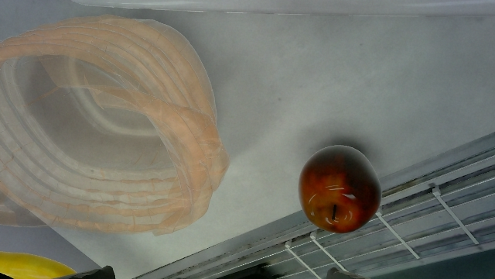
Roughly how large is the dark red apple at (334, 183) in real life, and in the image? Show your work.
Physical size ≈ 7.9 cm
Edges: (318, 150), (358, 229)
Size in the image = √((358 - 318)² + (229 - 150)²) = 89 px
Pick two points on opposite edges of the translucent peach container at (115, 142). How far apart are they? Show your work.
Physical size ≈ 20.9 cm
Edges: (115, 15), (115, 234)
Size in the image = 234 - 15 = 219 px
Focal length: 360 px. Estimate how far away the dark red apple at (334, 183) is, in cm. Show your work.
Distance = focal length · physical size / size in the image = 360 · 7.9 / 89 = 32.0 cm
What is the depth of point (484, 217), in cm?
38.6
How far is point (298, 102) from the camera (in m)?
0.37
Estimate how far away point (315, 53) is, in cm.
33.1
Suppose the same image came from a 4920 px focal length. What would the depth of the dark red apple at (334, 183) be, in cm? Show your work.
Distance = focal length · physical size / size in the image = 4920 · 7.9 / 89 = 436.7 cm
